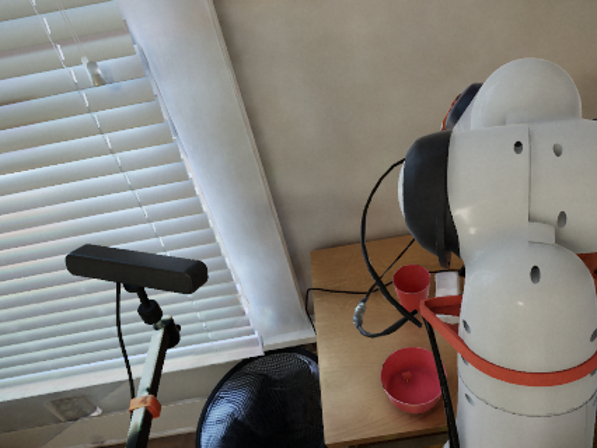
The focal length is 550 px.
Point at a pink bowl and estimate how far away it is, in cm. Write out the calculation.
Position in the image: (397, 391)
Edges: (402, 348), (418, 412)
Size in pixels = √((418 − 402)² + (412 − 348)²) = 66 px
True size ≈ 12.0 cm
Distance from the camera = focal length × true size / size in pixels = 550 × 12.0 / 66 = 100.0 cm
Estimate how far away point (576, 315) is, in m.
0.385
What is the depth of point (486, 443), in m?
0.442
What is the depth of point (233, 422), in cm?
150.2
